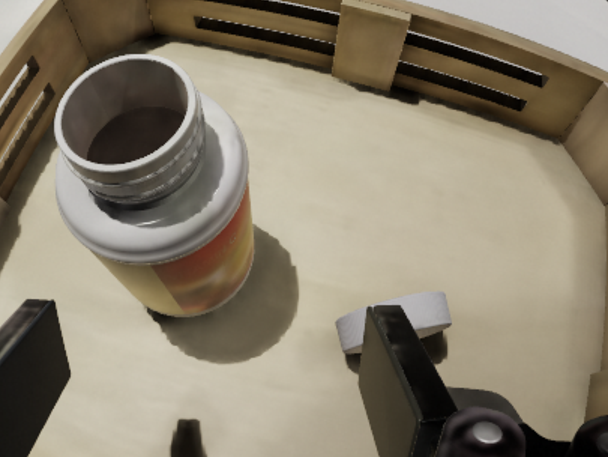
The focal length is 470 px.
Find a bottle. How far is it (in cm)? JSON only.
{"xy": [135, 191], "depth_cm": 10.6}
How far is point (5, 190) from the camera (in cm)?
19.9
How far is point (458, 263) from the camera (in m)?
0.186
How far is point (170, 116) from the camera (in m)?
0.152
